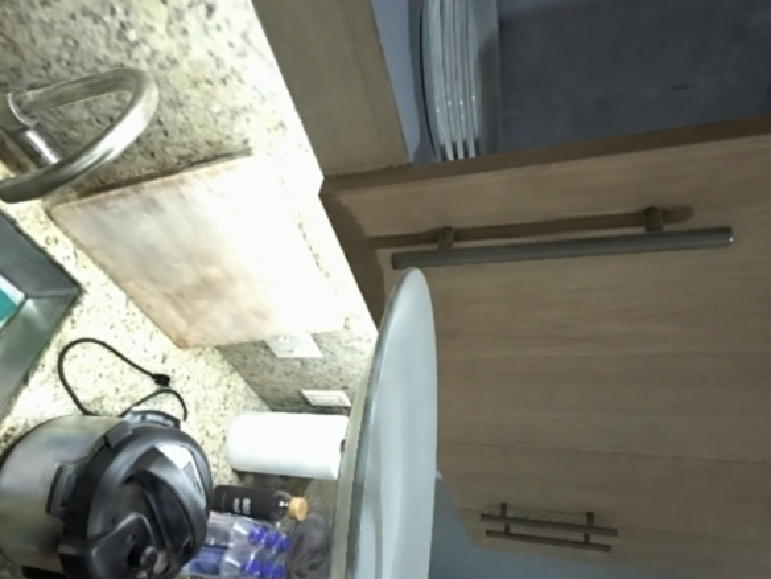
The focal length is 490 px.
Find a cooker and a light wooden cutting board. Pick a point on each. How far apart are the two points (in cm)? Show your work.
Cooker: at (112, 530), depth ~ 60.5 cm
Light wooden cutting board: at (207, 286), depth ~ 88.5 cm
Difference in the image plane ~ 34.3 cm
Depth difference = 88.5 - 60.5 = 28.0 cm
Distance = sqrt(difference in the image plane**2 + depth difference**2) = sqrt(34.3**2 + 28.0**2) = 44.3 cm
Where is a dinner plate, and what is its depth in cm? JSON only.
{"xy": [365, 516], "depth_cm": 24.5}
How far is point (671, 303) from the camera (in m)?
0.371
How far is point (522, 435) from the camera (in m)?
0.597
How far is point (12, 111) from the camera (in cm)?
63.0
